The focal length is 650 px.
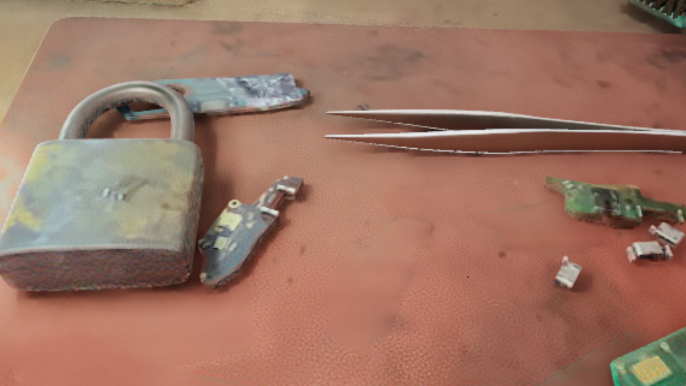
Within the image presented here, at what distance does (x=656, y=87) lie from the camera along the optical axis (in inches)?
9.12

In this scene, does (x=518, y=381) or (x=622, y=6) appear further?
(x=622, y=6)

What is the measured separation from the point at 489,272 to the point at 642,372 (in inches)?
1.72

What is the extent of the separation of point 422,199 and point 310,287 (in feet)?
0.149

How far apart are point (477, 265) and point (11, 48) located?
0.188 metres

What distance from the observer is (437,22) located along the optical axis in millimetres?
262

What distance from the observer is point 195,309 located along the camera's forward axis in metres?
0.166

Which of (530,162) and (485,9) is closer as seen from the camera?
(530,162)

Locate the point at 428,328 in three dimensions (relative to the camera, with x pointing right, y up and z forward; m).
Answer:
(0.022, -0.034, 0.164)

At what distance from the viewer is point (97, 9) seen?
26.3 cm

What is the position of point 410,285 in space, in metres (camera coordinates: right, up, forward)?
(0.018, -0.025, 0.173)

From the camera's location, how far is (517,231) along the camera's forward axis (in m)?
0.186

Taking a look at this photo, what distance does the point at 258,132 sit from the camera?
0.211 meters

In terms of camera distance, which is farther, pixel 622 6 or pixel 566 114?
pixel 622 6

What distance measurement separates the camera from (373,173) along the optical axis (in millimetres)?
200

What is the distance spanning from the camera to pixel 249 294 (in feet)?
0.557

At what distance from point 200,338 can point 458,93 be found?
0.403 feet
